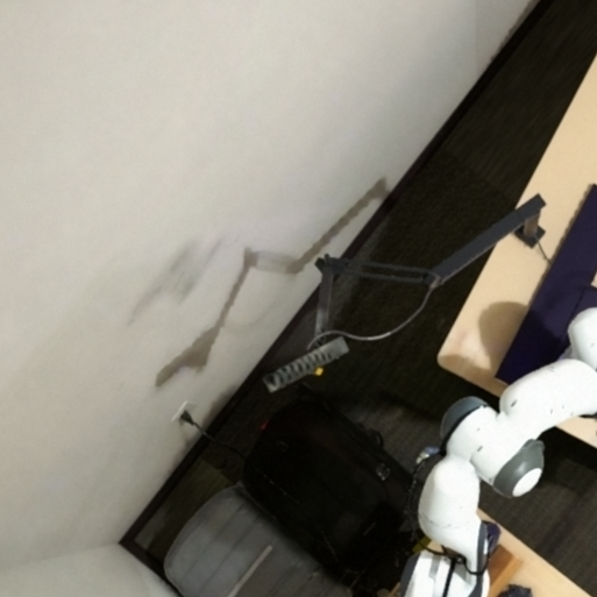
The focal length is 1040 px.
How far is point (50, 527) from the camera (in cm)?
256.7
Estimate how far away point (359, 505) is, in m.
3.048
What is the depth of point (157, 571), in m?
3.249
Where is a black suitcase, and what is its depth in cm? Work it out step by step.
Pixel: (340, 459)
Edges: (269, 420), (398, 529)
Apparent span = √((398 − 269)² + (529 − 420)²) = 169 px
Physical span ≈ 50.4 cm
Distance = focal length × physical span ÷ apparent span = 1040 × 50.4 ÷ 169 = 310.2 cm
